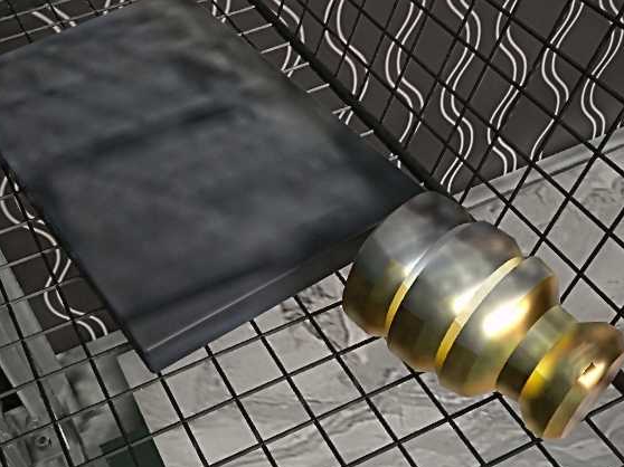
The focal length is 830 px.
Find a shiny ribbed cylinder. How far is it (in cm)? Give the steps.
Position in the image: (457, 316)
Edges: (371, 233), (594, 403)
Apparent span = √((594 − 371)² + (403 − 233)²) = 280 px
Physical span ≈ 4.8 cm
Depth = focal length × physical span ÷ apparent span = 830 × 4.8 ÷ 280 = 14.2 cm
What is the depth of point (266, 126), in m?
0.20
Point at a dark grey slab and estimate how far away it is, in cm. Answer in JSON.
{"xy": [194, 153], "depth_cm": 19.7}
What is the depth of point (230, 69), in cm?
21.8
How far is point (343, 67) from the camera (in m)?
0.51
